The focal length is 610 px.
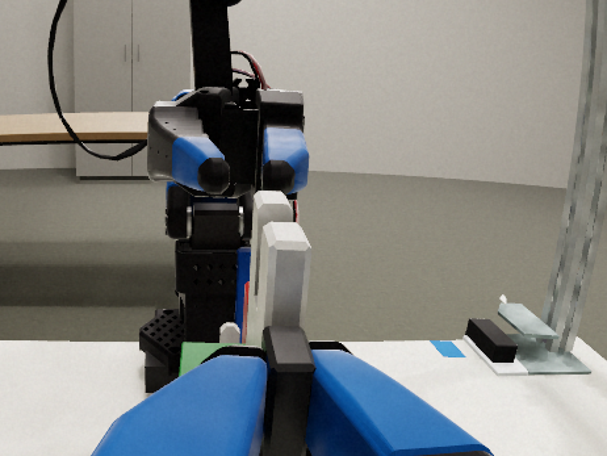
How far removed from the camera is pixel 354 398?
66 millimetres

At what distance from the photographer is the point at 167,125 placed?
228 millimetres

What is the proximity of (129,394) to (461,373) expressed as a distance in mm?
283

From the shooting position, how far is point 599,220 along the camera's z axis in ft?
1.730

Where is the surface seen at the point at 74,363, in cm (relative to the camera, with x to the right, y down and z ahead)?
(-18.7, 11.0, 46.2)

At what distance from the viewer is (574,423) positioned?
44.2 centimetres

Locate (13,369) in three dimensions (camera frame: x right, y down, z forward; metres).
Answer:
(-0.232, 0.113, 0.438)

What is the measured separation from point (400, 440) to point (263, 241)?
4.2 centimetres

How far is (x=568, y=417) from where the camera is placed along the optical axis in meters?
0.451

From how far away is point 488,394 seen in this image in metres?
0.478

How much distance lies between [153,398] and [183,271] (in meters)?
0.327

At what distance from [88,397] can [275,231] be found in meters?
0.383

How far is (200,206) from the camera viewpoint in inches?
15.47

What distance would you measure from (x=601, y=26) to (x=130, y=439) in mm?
550

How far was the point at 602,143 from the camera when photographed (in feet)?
1.692

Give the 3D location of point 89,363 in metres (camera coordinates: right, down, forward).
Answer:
(-0.174, 0.110, 0.465)

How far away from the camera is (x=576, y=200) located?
0.539 meters
